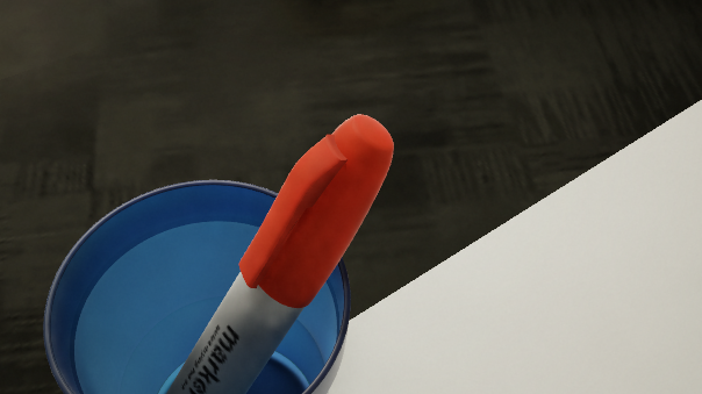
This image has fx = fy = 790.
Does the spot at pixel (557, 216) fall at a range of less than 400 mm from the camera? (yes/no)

Yes.

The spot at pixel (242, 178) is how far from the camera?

1094 mm.

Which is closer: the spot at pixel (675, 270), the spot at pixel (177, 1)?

The spot at pixel (675, 270).

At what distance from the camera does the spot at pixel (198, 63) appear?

1227 mm.

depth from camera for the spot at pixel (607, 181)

326 mm.

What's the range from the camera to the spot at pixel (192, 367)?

223 mm.

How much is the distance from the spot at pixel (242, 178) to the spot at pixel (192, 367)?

880 mm.

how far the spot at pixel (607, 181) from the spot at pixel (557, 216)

29 mm.

